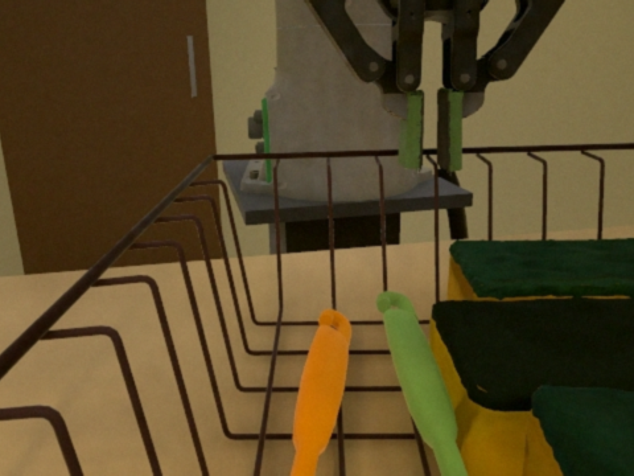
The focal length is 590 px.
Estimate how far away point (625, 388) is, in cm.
17.4
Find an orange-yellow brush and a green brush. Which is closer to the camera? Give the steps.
Orange-yellow brush: at (332, 364), depth ≈ 22.8 cm
Green brush: at (429, 381), depth ≈ 19.8 cm
Compare the depths: 19.8 < 22.8
Answer: green brush
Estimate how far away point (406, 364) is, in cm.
21.0
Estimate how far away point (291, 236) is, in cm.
55.8
